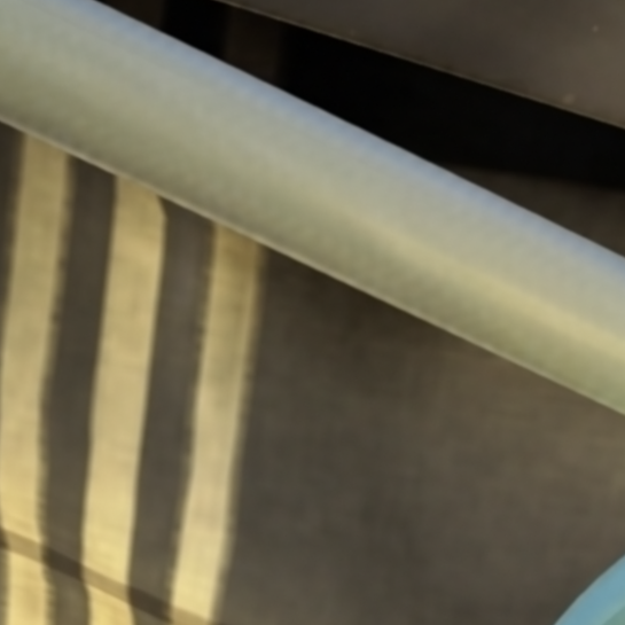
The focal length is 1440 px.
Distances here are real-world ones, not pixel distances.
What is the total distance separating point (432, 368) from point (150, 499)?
3.6cm

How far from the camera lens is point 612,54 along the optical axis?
0.112 m

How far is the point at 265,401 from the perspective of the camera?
0.170m

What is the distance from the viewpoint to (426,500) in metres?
0.172

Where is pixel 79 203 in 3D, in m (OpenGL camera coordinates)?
(-0.025, 0.012, -0.160)

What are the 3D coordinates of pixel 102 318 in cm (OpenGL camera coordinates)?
(-2.4, -0.1, -16.5)

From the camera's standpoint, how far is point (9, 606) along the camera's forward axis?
19.2cm

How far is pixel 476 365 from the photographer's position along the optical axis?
16.5 cm

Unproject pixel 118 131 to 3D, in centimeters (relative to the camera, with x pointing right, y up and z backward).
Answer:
(-0.9, 0.8, -6.7)

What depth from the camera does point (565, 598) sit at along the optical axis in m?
0.174

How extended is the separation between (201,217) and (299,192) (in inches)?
3.55

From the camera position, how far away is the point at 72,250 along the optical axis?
162 mm

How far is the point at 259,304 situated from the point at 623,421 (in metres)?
0.045

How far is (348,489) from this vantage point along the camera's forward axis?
0.171m

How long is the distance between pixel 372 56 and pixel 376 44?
0.024 metres

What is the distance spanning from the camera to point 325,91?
13.8cm
